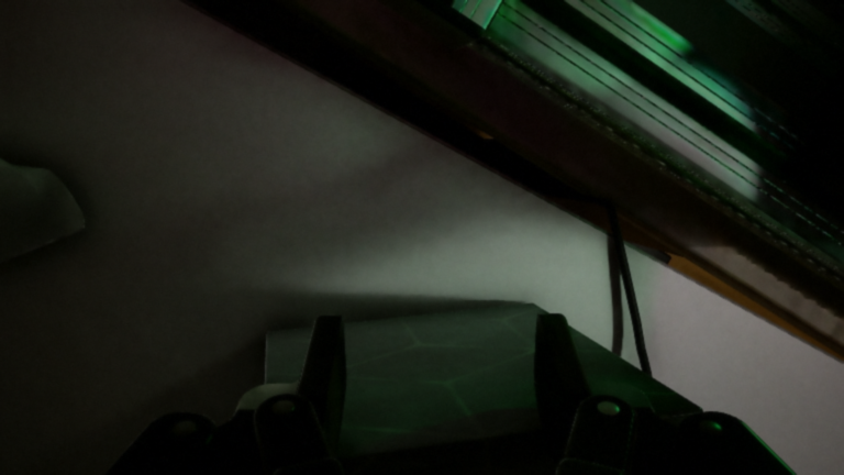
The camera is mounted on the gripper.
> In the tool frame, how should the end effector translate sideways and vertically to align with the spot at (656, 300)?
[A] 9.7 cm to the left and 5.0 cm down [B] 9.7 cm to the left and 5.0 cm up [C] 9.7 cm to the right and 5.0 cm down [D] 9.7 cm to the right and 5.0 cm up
C
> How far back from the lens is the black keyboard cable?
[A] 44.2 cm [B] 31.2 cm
B
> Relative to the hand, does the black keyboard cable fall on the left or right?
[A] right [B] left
A
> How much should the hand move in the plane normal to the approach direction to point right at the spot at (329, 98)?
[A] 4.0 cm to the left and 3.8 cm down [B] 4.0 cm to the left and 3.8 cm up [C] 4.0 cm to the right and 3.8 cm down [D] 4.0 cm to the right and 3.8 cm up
B
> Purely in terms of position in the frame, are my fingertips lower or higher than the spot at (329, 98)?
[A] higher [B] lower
B
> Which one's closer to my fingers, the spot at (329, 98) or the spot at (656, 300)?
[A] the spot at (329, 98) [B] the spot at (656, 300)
A
